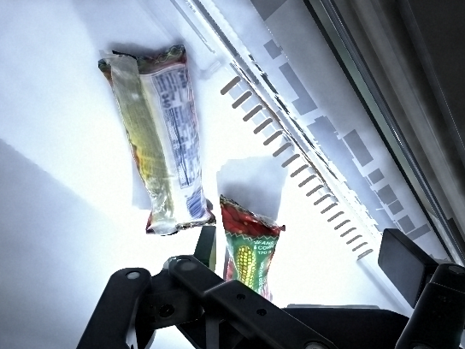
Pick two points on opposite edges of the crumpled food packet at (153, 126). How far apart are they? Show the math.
Real span ~ 16.3 cm
Endpoints: (141, 56), (173, 234)
Span in the image = sqrt((173 - 141)**2 + (234 - 56)**2) = 181 px
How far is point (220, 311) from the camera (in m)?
0.091
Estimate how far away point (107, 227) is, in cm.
32.7
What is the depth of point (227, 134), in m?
0.292
